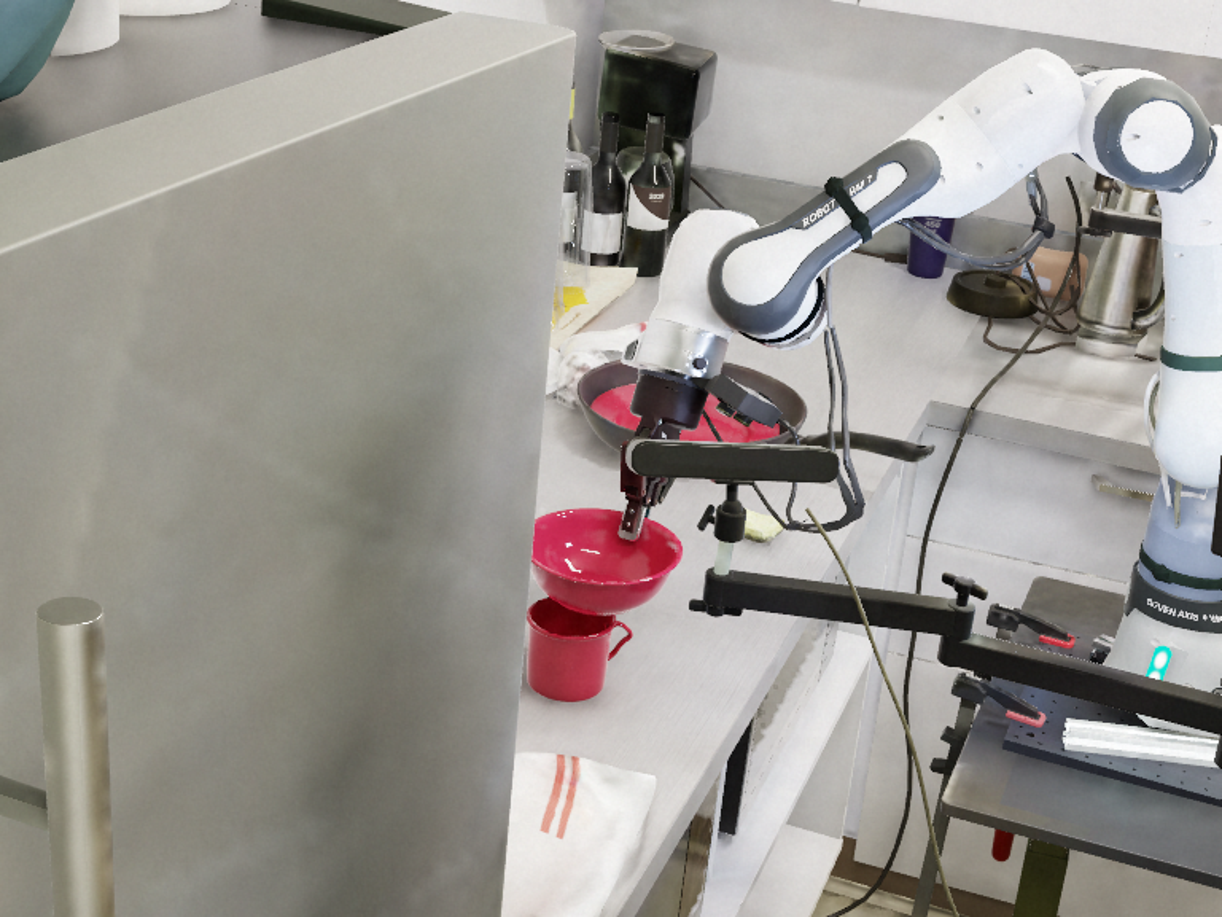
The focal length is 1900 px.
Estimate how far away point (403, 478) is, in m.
1.070
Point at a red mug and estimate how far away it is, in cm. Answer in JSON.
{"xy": [560, 661], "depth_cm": 191.4}
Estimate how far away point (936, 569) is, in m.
2.926
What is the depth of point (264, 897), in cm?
102.0
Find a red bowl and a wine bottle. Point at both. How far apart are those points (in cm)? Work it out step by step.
Red bowl: at (621, 578), depth ≈ 197.5 cm
Wine bottle: at (651, 198), depth ≈ 313.9 cm
Offset in the image plane ≈ 55.7 cm
Depth offset = 313.9 - 197.5 = 116.4 cm
Total distance = sqrt(offset in the image plane^2 + depth offset^2) = sqrt(55.7^2 + 116.4^2) = 129.0 cm
